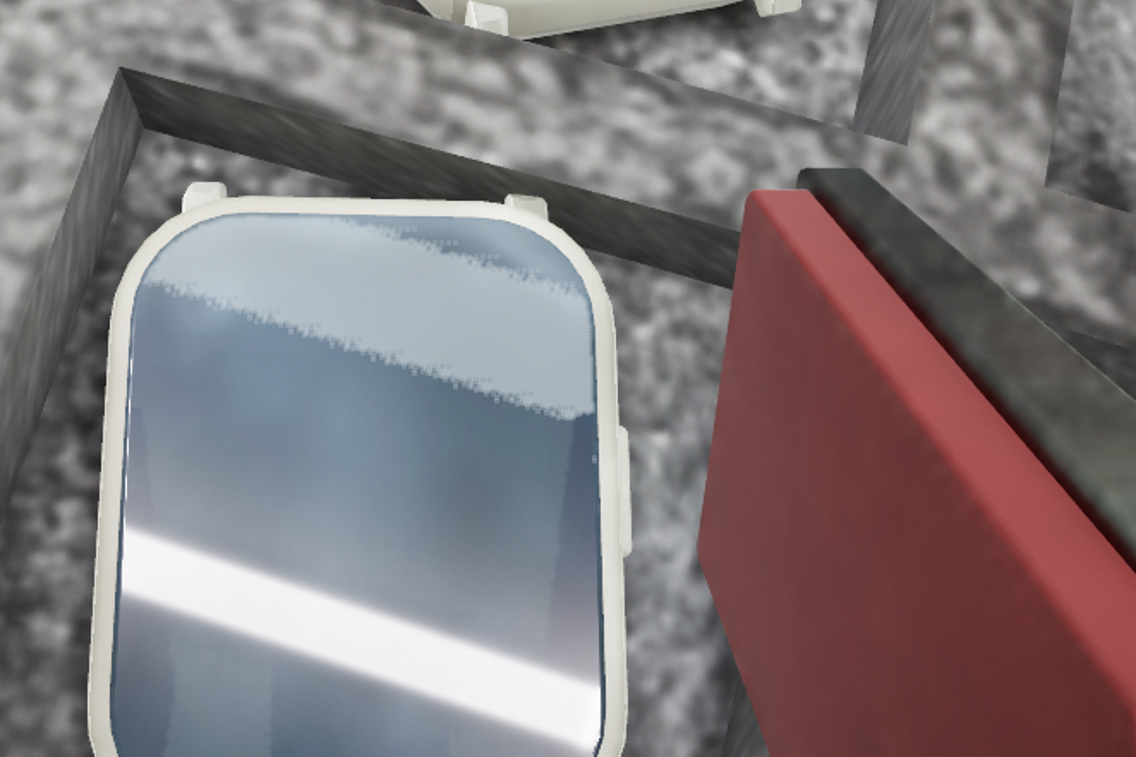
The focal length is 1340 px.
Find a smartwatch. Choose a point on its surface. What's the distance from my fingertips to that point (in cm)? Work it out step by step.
Where the fingertips would meet: pixel (351, 377), depth ~ 7.5 cm
Smartwatch: pixel (445, 569), depth ~ 9.5 cm
Ahead = object depth - fingertip depth = 9.5 - 7.5 = 2.0 cm
Right of the fingertips ~ 0.6 cm
Down from the fingertips ~ 1.4 cm
Distance = sqrt(ahead**2 + right**2 + down**2) = sqrt(2.0**2 + 0.6**2 + 1.4**2) = 2.5 cm
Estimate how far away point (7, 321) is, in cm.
9.8
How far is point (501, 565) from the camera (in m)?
0.10
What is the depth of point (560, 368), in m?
0.10
